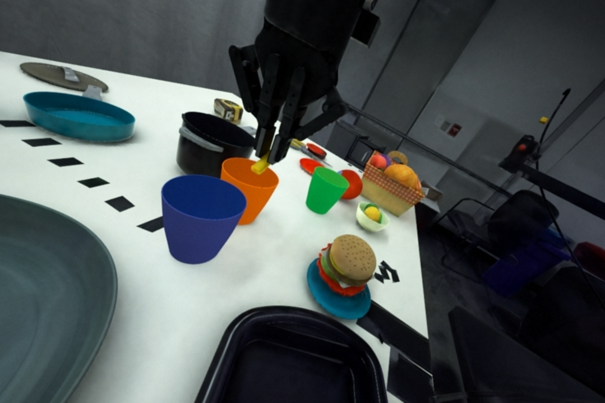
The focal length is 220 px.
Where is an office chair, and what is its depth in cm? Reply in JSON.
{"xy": [513, 214], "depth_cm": 149.6}
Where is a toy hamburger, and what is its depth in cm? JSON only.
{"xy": [353, 263], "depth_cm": 27.0}
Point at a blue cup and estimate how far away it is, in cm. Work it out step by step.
Pixel: (192, 203)
Edge pixels: (202, 175), (207, 261)
Span in pixels = √((207 - 202)² + (261 - 175)²) = 86 px
True span ≈ 9.8 cm
Depth = focal length × true span / span in pixels = 220 × 9.8 / 86 = 25.1 cm
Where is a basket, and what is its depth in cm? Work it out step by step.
Pixel: (390, 197)
Edge pixels: (364, 170), (418, 202)
Span in pixels = √((418 - 364)² + (202 - 170)²) = 63 px
True span ≈ 17.1 cm
Depth = focal length × true span / span in pixels = 220 × 17.1 / 63 = 59.7 cm
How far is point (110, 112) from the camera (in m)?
0.39
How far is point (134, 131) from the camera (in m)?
0.39
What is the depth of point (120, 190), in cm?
27.8
